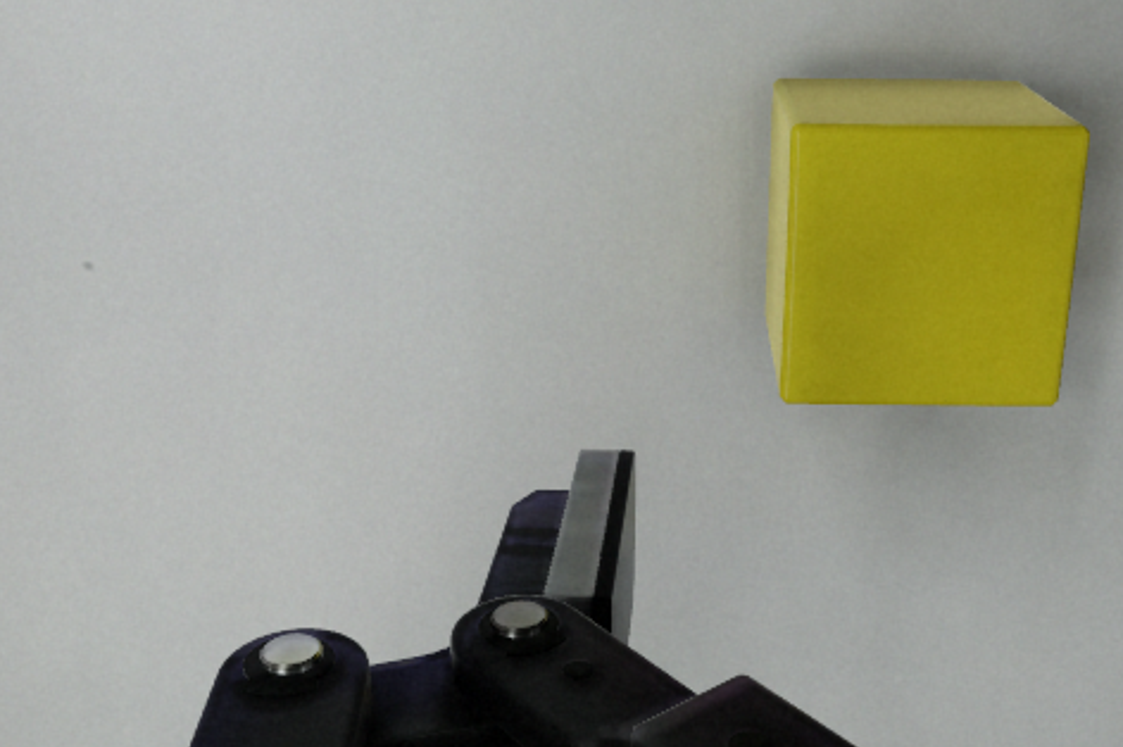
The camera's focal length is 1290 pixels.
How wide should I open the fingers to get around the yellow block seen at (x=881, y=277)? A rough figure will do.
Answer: 6 centimeters
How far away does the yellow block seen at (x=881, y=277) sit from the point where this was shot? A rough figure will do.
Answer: 22 centimeters
